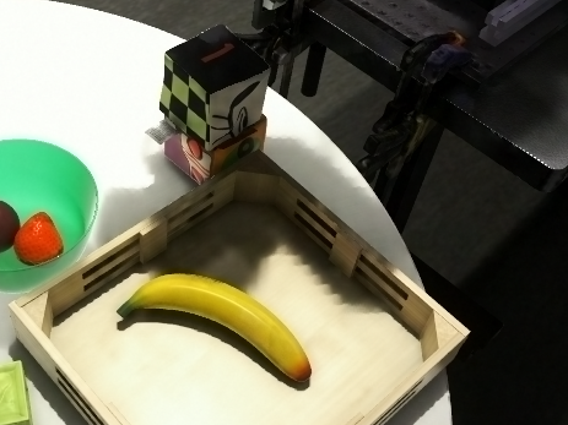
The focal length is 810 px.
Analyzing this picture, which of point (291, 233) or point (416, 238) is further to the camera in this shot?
point (416, 238)

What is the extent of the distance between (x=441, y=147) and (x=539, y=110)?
1.01m

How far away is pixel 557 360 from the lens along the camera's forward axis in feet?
5.43

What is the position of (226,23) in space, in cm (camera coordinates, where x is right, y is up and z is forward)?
(-15.5, 50.6, 217.5)

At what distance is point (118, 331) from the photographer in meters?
0.74

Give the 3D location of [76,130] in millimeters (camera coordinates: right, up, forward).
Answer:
(-230, 91, 894)

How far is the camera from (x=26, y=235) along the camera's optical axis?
74.1cm

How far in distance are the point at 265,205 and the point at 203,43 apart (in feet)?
0.60

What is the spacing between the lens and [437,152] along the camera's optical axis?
1.98m

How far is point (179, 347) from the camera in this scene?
74.2 centimetres

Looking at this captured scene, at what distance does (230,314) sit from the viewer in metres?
0.73

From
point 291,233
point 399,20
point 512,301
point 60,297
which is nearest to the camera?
point 60,297

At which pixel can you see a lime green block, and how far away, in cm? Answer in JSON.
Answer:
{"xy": [6, 421], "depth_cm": 62.8}

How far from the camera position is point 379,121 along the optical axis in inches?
40.38

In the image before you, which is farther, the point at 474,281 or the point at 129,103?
the point at 474,281

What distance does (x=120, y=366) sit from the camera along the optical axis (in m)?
0.72

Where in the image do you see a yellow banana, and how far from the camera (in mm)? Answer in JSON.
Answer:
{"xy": [222, 299], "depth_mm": 736}

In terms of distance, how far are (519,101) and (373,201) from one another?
0.24 meters

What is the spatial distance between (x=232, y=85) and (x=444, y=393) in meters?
0.35
